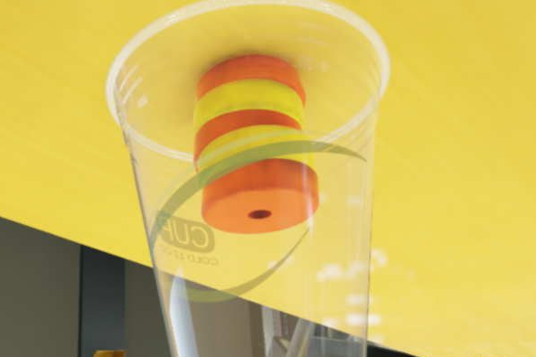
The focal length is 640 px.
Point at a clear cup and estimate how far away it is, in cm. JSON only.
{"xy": [223, 228], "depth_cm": 17.1}
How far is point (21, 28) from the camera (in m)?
0.188
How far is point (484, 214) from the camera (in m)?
0.329
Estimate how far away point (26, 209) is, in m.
0.305
